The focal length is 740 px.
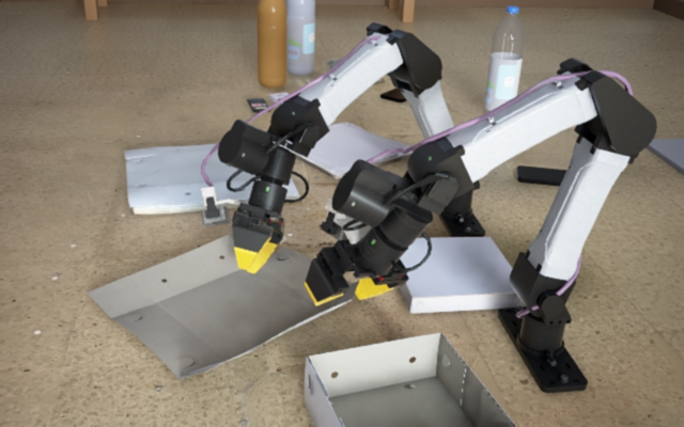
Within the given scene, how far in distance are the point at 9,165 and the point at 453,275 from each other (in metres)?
1.065

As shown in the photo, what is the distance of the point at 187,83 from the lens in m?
2.321

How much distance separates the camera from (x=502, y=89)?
6.651 feet

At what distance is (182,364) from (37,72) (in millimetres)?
1661

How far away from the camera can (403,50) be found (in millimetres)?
1222

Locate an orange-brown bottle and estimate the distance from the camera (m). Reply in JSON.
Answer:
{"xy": [266, 25], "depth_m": 2.215}

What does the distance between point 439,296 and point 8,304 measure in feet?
2.293

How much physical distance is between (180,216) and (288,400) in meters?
0.604

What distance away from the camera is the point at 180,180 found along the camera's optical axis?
1.589 m

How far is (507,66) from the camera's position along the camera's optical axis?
1999mm

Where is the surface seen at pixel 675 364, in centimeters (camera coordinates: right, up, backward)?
(50.4, -22.8, -111.4)

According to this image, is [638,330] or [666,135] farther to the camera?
[666,135]

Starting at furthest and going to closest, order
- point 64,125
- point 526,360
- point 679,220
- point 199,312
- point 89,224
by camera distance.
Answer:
point 64,125 > point 679,220 > point 89,224 > point 199,312 > point 526,360

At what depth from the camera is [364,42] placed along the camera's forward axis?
122.0cm

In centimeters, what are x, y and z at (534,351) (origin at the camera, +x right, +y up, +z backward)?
(28.7, -20.6, -109.8)

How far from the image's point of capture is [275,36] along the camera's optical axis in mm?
2229

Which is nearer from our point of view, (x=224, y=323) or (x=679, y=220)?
(x=224, y=323)

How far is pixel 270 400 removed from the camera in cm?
100.7
